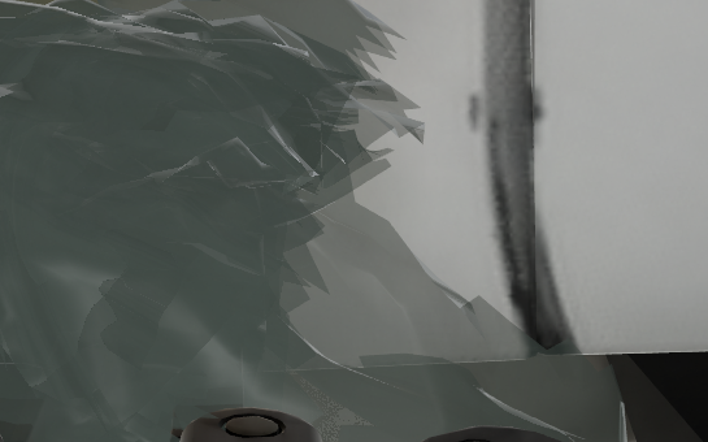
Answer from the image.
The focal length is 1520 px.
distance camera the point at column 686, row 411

39.0 in

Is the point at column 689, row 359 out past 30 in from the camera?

Yes

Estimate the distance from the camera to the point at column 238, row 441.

4.8 in

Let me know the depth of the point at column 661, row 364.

42.3 in

